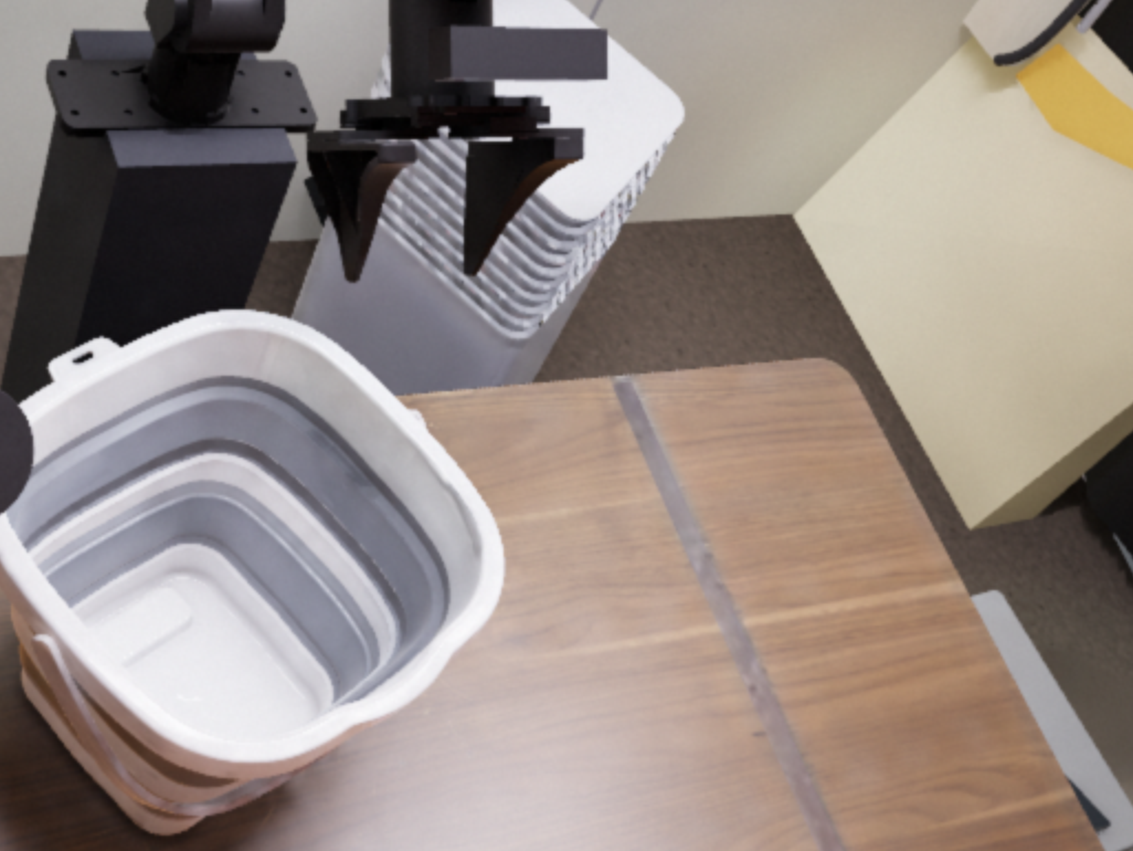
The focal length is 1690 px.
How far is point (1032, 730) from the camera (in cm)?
123.7
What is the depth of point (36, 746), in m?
0.960
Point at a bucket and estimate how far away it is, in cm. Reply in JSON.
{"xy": [228, 518], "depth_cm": 101.8}
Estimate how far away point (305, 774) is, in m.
1.010
